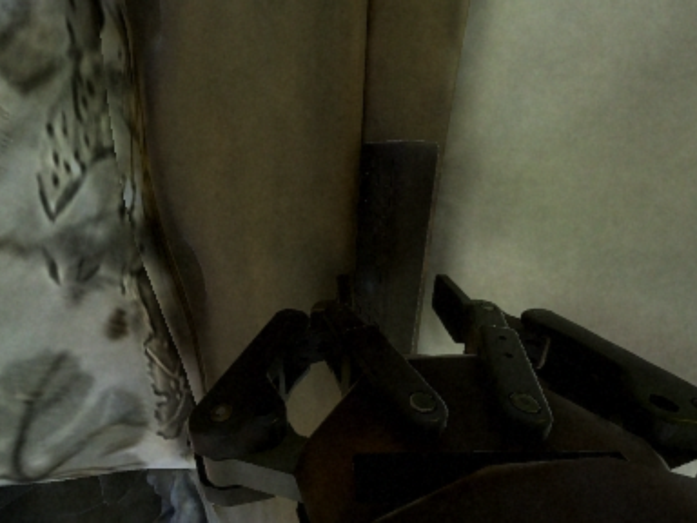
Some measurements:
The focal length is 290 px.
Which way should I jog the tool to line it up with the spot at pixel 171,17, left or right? Left
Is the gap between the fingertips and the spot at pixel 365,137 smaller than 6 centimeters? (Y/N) N
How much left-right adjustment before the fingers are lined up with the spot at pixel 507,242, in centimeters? Right by 7.7 centimeters
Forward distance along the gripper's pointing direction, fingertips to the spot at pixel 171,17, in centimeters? 1.0 centimeters
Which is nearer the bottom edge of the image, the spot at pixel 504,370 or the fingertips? The spot at pixel 504,370
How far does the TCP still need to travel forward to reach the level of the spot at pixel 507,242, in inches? 0.8 inches
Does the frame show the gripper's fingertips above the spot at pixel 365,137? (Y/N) N
